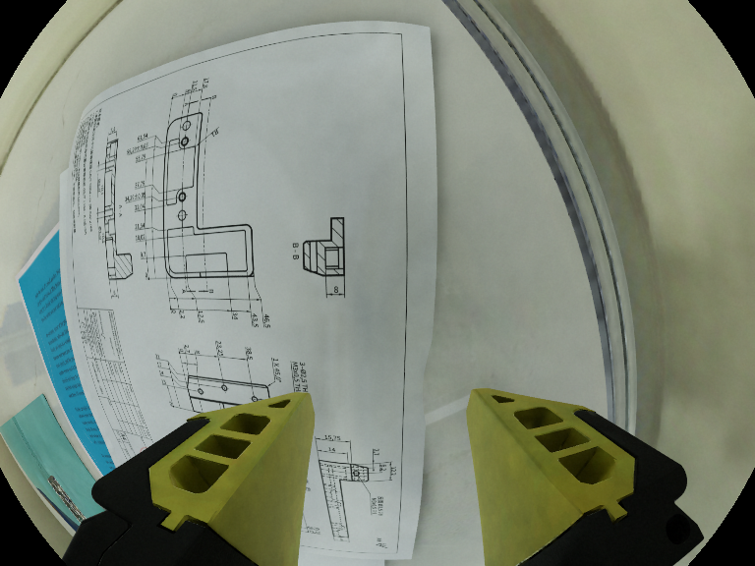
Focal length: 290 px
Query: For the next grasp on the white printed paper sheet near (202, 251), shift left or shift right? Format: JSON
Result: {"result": "left"}
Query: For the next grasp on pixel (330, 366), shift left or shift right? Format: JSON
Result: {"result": "left"}
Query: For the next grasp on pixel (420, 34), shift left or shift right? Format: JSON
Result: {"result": "right"}
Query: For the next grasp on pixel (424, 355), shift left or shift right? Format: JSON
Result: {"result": "right"}
